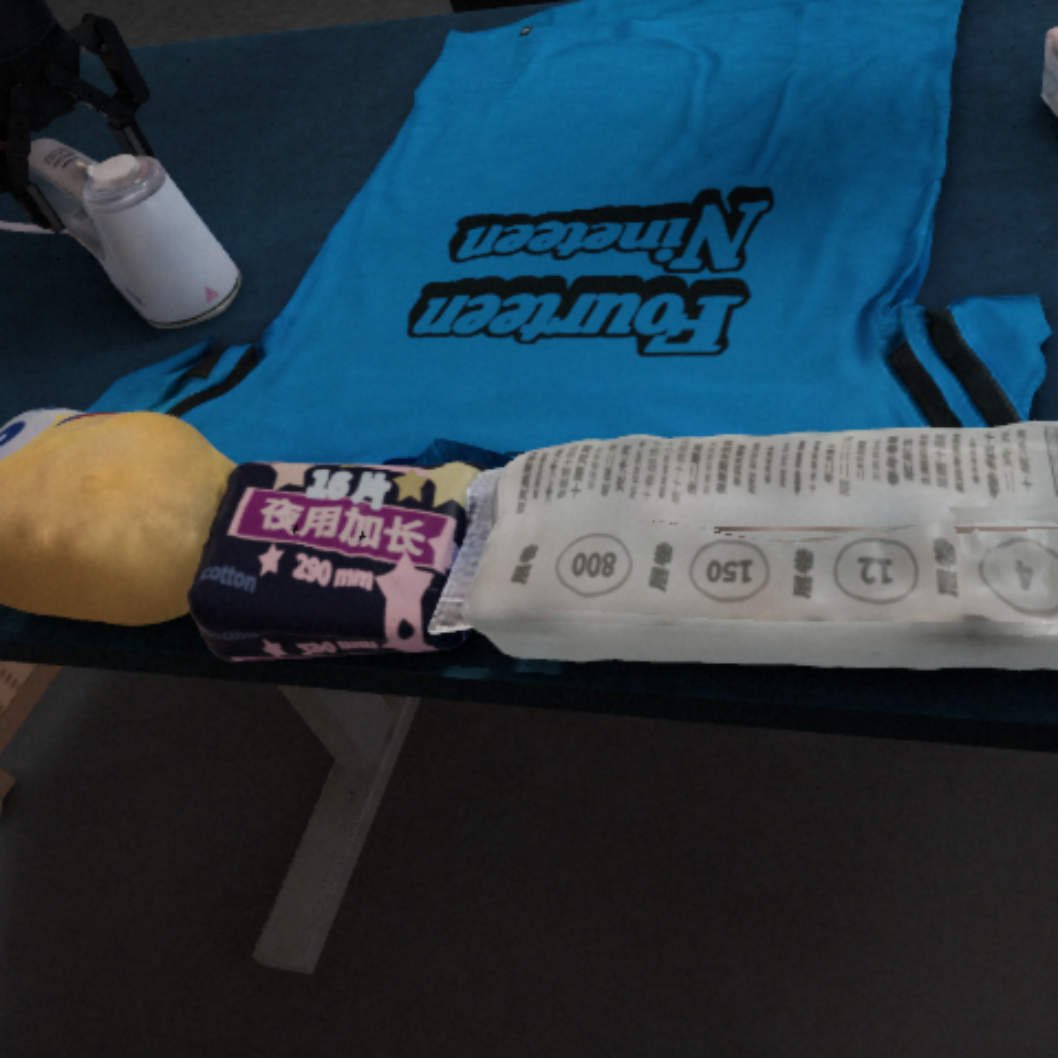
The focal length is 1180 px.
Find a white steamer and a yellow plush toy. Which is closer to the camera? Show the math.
White steamer: pixel (153, 258), depth ≈ 80.1 cm
Yellow plush toy: pixel (67, 534), depth ≈ 56.7 cm
Compare the depths: 56.7 < 80.1
Answer: yellow plush toy
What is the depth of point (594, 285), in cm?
76.6
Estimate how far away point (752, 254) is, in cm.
75.2
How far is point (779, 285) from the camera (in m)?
0.727
